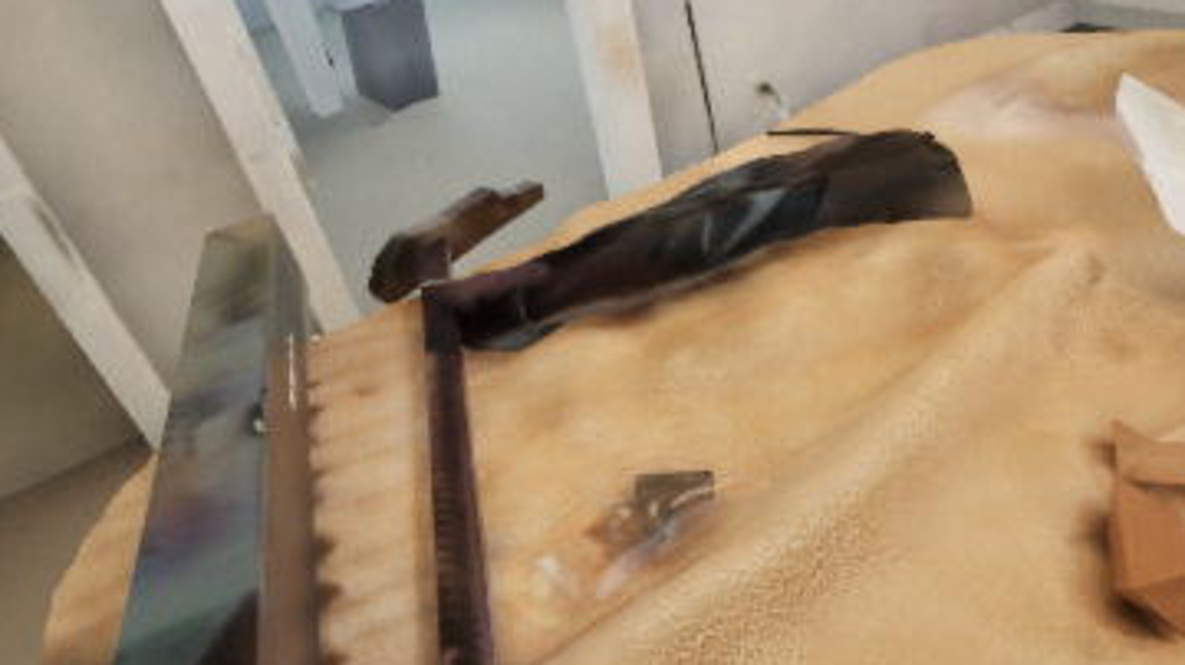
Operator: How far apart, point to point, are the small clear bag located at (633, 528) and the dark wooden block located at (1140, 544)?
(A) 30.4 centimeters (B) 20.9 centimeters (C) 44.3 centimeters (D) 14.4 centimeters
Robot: (B)
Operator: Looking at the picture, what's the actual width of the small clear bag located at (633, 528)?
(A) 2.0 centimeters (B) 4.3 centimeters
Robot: (B)
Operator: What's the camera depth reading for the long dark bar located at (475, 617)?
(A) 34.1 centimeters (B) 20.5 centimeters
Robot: (A)
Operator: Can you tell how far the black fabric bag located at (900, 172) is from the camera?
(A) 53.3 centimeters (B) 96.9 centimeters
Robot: (A)
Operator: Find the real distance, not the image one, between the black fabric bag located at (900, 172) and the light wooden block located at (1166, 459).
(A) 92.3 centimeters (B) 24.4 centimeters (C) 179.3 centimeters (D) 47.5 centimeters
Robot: (B)
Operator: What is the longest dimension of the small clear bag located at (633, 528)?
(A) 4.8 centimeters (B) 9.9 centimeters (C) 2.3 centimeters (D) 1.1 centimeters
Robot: (B)
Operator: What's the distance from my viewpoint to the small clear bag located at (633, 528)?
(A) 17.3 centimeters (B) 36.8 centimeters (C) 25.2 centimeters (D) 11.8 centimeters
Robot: (B)
